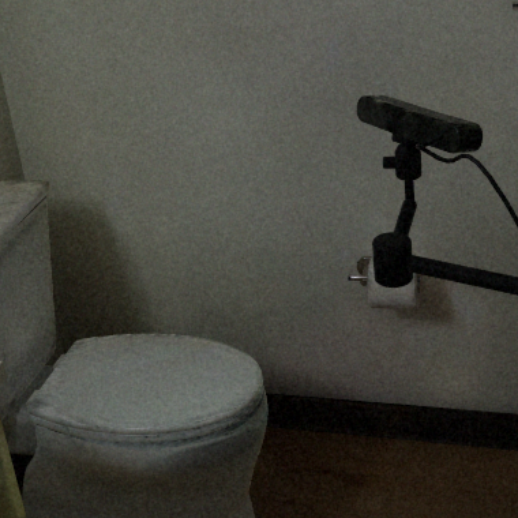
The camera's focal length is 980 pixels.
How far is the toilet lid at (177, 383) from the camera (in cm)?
215.8
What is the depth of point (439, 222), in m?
2.205
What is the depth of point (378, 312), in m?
2.357
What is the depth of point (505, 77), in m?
2.021
